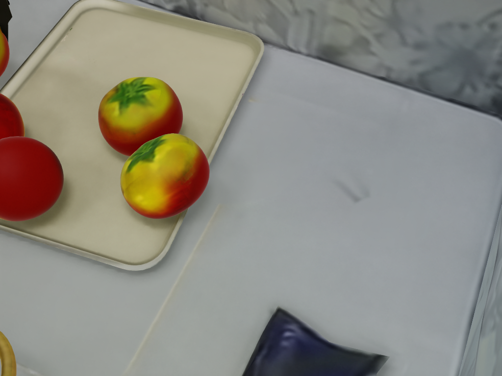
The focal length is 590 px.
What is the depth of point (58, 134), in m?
0.552
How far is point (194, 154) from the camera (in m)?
0.465
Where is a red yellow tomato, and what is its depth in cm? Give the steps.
Pixel: (135, 120)
Opposite edges: (100, 130), (176, 95)
Size in pixels = sqrt((176 - 100)^2 + (130 - 95)^2) = 84 px
True size: about 7.2 cm
Depth = focal length * true size / size in pixels = 590 * 7.2 / 84 = 50.6 cm
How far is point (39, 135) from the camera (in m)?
0.550
